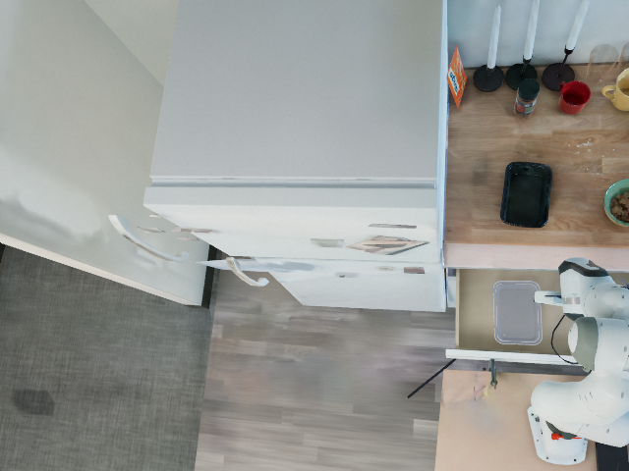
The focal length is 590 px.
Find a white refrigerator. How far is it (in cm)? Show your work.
Position in the image: (357, 219)
Edge pixels: (174, 223), (439, 224)
Apparent size = sqrt((439 - 174)**2 + (224 - 223)**2) = 265 px
Physical size ~ 66.2 cm
Distance = focal length * physical size / apparent size = 590 * 66.2 / 265 = 147.4 cm
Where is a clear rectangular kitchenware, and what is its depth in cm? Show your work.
Position in the image: (527, 328)
Edge pixels: (517, 280), (517, 344)
Apparent size = 344 - 280 = 64 px
Physical size ~ 21.4 cm
Distance = focal length * physical size / apparent size = 590 * 21.4 / 64 = 197.3 cm
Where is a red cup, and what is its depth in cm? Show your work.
Position in the image: (569, 91)
Edge pixels: (574, 80), (574, 113)
Apparent size = 113 - 80 = 33 px
Physical size ~ 10.7 cm
Distance = focal length * physical size / apparent size = 590 * 10.7 / 33 = 191.3 cm
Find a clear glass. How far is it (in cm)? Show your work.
Position in the image: (604, 59)
Edge pixels: (586, 80), (612, 45)
Apparent size = sqrt((612 - 586)**2 + (80 - 45)**2) = 44 px
Physical size ~ 13.7 cm
Distance = focal length * physical size / apparent size = 590 * 13.7 / 44 = 183.7 cm
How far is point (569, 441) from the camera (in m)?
1.753
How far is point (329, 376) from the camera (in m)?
2.855
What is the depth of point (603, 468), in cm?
180.1
